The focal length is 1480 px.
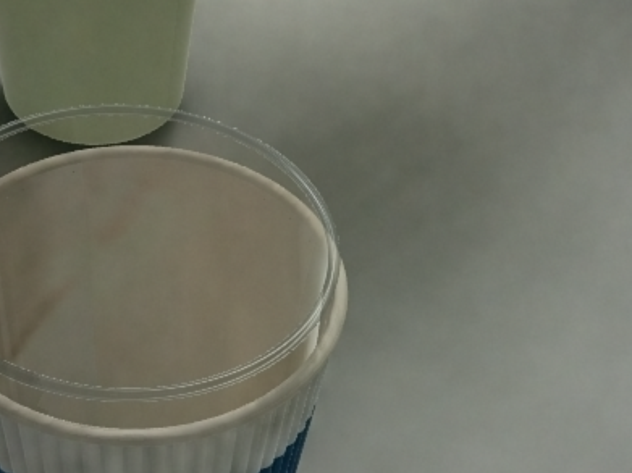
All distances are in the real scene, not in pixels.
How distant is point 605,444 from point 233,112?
0.524 ft

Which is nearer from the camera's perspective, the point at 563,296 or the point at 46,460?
the point at 46,460

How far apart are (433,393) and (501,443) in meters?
0.022

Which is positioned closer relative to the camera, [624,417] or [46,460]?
[46,460]

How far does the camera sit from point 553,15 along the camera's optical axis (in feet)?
1.677

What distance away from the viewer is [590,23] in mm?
509

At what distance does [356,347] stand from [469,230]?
60 mm

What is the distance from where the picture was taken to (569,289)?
409mm

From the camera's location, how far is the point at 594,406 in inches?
14.87

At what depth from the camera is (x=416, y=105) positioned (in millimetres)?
466

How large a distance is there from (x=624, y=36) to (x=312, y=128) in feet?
0.408

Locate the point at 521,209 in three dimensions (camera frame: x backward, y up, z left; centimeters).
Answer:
(-43.3, 0.8, -6.0)

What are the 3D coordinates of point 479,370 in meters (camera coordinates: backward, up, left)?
(-0.384, -0.035, -0.043)

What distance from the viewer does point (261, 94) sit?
18.25 inches

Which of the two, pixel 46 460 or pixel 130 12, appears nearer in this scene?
pixel 46 460

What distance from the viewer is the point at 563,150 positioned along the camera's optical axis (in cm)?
45.5

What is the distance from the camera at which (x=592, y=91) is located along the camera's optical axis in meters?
0.480
